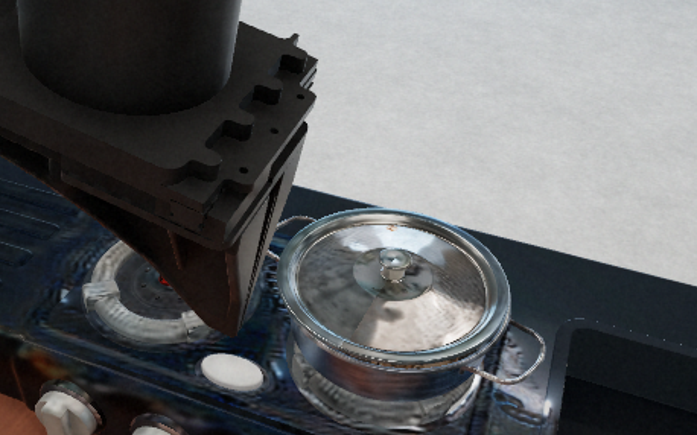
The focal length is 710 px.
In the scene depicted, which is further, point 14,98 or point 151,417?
point 151,417

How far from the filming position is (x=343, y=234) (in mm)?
330

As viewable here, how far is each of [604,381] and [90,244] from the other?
276 millimetres

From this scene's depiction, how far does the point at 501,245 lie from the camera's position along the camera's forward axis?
39.7 cm

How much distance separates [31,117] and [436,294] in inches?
7.03

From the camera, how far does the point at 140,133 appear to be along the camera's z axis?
17.6 centimetres

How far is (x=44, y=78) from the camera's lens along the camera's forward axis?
17.7 centimetres

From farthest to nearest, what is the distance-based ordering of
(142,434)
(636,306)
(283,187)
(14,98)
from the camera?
(636,306)
(142,434)
(283,187)
(14,98)

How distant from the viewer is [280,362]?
0.320 metres

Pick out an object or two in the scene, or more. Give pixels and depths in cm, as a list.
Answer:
- silver pot [362, 373]: 27.9 cm
- white stove button [245, 373]: 30.9 cm
- pot lid [346, 254]: 31.5 cm

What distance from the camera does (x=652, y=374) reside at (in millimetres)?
353

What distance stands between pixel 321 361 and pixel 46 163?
0.440 ft

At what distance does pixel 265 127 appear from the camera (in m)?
0.199

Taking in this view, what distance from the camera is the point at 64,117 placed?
0.172 m

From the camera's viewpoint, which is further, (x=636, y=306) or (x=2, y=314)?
(x=636, y=306)

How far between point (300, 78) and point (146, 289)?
0.171 meters

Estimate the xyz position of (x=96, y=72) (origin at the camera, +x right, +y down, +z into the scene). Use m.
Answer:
(-0.061, -0.035, 0.170)

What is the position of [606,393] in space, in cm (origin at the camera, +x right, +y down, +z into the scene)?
(12.9, 8.9, 36.2)
